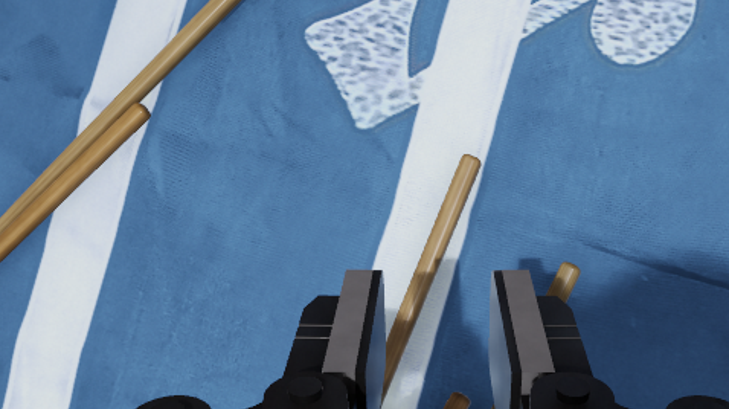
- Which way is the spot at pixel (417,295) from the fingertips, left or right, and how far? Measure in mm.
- left 7 mm
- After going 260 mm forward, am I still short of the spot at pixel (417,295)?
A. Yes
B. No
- B
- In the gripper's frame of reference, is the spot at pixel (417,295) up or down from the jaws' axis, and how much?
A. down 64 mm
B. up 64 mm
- A
